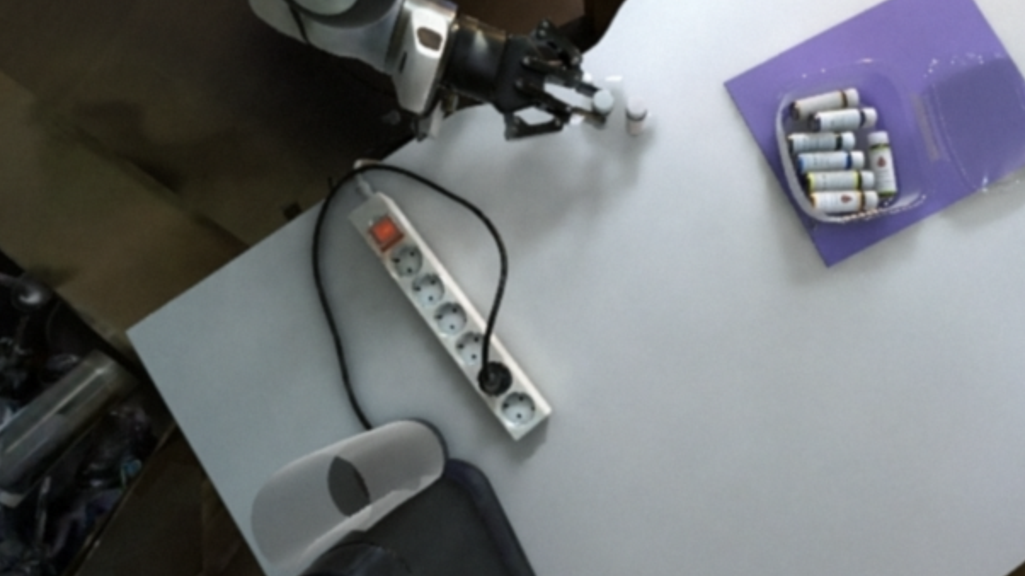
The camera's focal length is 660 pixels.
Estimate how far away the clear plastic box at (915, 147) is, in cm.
75.2
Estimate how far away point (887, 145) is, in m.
0.768
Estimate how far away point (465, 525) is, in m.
0.676
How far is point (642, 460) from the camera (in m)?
0.752
